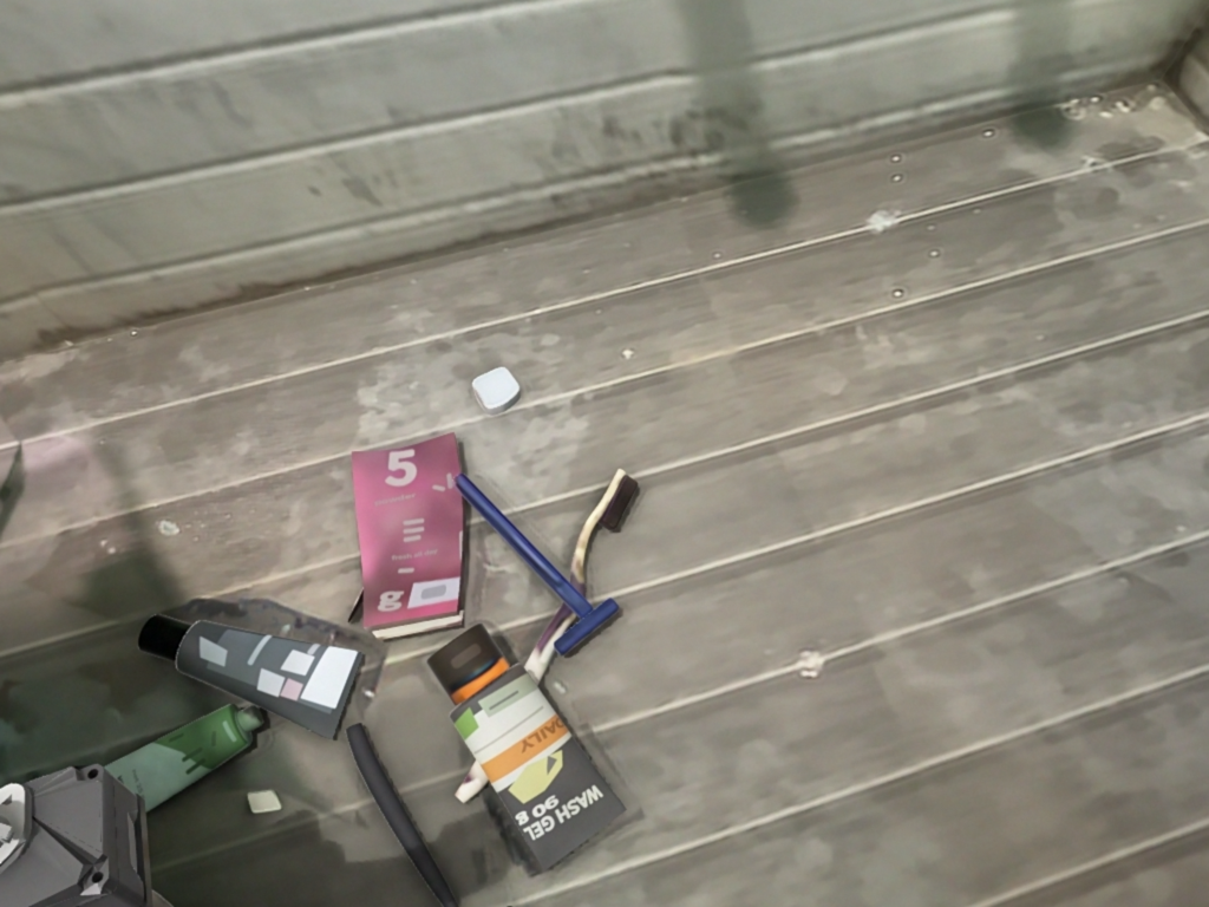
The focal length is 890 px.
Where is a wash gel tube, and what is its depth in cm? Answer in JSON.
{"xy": [533, 746], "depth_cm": 41.8}
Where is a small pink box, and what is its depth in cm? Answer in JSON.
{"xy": [410, 588], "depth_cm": 47.3}
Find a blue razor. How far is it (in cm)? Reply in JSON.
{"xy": [577, 632], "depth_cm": 45.8}
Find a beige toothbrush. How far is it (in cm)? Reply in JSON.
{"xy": [608, 504], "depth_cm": 49.3}
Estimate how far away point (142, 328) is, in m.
0.563
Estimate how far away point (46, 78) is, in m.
0.404
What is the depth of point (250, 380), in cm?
54.5
